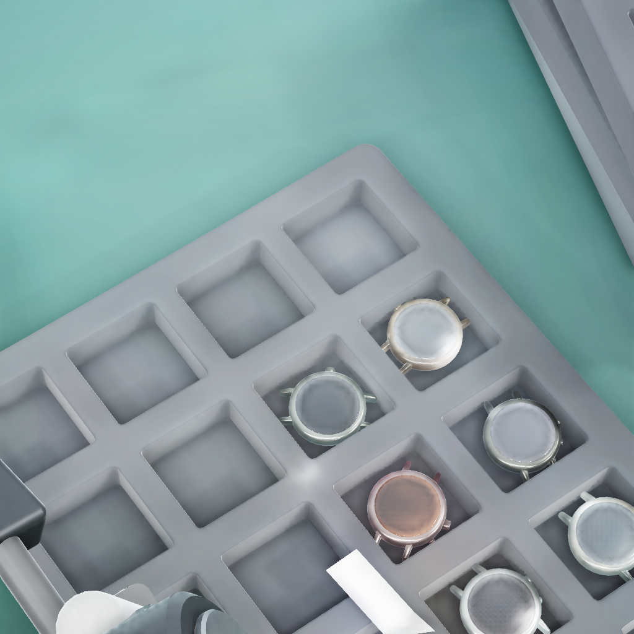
Prompt: Report the depth value at pixel (68, 30). Tell me briefly.
Response: Around 1110 mm.

Prompt: Compute the norm of the vector from pixel (319, 217) to pixel (138, 212). Tell me briefly.
Response: ~104 mm

Prompt: Is it more than 1900 mm from the camera to pixel (396, 290)?
Response: no

Prompt: Quick one: pixel (522, 68) or pixel (13, 552), which is farther out from the camera? Answer in a sentence.
Response: It's pixel (522, 68).

Prompt: how far apart pixel (522, 68) and pixel (396, 290)
Tell me briefly.
Response: ~188 mm

Prompt: the depth at pixel (582, 38)? Answer in a sentence.
Response: The depth is 966 mm.

